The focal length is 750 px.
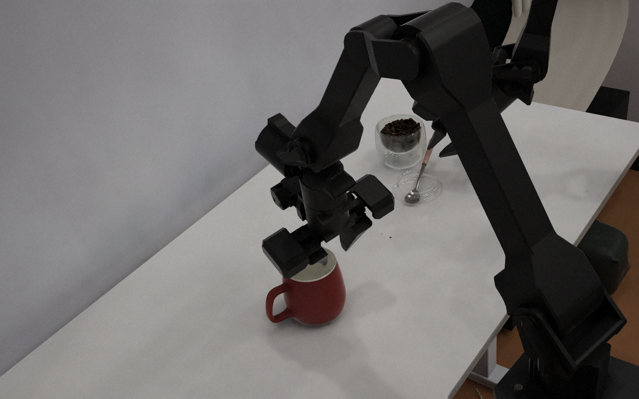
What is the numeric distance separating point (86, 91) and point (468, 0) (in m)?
1.24

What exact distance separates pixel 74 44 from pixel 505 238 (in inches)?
27.59

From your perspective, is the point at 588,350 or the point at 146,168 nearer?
the point at 588,350

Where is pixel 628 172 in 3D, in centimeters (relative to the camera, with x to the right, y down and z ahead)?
(105.3, -9.3, 256.4)

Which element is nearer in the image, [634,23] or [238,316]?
[238,316]

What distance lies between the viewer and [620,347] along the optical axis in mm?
1951

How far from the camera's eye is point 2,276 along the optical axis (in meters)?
1.08

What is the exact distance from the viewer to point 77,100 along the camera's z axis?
3.637ft

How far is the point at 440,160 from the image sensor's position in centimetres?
142.2

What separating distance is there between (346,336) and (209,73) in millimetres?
531

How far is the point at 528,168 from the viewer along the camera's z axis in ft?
4.47

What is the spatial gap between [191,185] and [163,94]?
186mm

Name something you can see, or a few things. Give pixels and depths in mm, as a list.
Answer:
- clear coffee cup (397, 146): 1363 mm

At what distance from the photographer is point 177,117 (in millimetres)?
1280

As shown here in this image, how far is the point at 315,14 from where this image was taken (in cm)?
151.2

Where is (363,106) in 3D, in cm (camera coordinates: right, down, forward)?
(4.8, -10.1, 82.3)

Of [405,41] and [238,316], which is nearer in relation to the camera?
[405,41]

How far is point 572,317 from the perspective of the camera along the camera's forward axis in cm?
67.5
